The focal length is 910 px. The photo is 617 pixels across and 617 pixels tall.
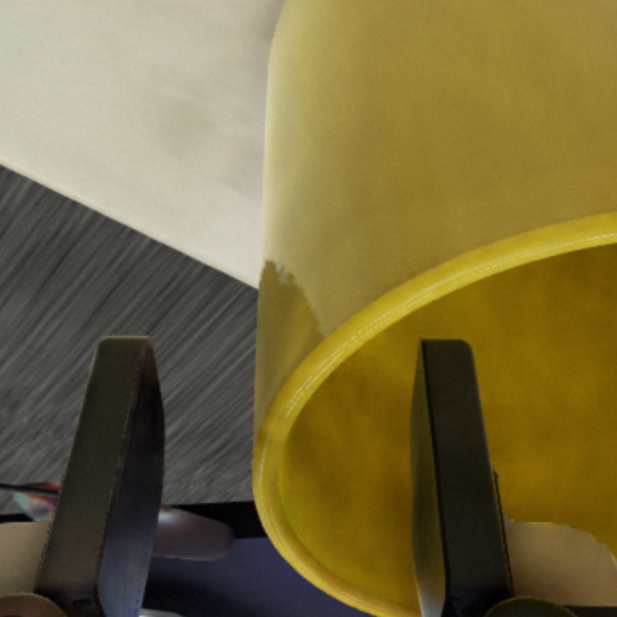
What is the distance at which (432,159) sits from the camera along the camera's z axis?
0.330ft

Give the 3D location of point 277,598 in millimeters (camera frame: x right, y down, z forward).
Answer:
(-24, 222, 707)

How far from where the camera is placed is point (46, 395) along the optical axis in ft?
5.67

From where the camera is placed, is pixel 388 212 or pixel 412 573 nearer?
pixel 388 212

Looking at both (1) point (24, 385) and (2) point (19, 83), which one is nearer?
(2) point (19, 83)

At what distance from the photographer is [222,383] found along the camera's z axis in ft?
5.68

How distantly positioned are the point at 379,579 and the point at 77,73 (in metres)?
0.12

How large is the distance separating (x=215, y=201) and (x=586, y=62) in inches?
4.67

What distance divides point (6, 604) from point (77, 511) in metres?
0.01

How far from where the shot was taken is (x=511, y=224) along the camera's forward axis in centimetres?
8.8

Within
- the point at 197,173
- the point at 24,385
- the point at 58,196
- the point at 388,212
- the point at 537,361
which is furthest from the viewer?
the point at 24,385

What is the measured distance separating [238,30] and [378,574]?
0.350ft

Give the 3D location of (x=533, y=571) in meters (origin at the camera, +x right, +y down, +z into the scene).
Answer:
(0.024, 0.028, 0.096)

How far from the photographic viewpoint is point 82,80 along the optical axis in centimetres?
18.6

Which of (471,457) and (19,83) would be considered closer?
(471,457)

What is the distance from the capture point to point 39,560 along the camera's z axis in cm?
9.8

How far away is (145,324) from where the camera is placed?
160.6 centimetres

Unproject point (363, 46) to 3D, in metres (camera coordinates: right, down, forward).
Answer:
(0.008, -0.037, 0.127)

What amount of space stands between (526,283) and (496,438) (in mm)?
40

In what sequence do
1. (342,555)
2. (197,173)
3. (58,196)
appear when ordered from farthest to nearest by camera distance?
(58,196) → (197,173) → (342,555)

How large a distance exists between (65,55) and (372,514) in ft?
0.36

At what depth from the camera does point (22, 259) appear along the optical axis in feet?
4.86

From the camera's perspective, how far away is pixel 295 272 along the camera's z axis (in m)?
0.11
